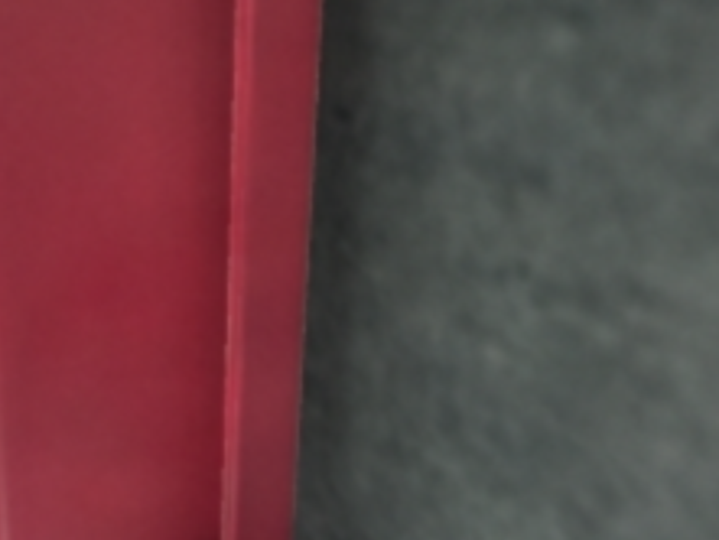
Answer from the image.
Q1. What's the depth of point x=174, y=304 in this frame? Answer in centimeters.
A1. 11.8 cm

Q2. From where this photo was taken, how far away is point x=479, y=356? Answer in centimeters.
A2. 12.1 cm

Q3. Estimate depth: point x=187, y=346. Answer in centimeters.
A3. 12.1 cm

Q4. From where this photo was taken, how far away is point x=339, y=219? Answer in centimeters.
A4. 13.7 cm

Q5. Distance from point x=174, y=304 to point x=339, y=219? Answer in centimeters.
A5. 2.8 cm

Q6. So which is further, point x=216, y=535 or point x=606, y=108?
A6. point x=216, y=535

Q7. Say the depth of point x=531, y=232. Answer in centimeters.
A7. 11.2 cm

